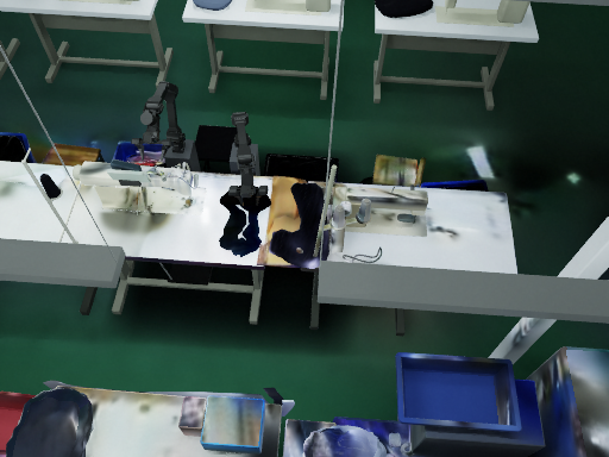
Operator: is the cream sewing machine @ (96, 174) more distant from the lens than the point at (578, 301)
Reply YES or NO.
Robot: YES.
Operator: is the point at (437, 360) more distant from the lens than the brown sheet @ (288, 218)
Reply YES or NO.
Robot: NO.
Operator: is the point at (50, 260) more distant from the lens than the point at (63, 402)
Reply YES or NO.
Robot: NO.
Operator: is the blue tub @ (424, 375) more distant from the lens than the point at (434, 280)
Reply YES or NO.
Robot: YES.
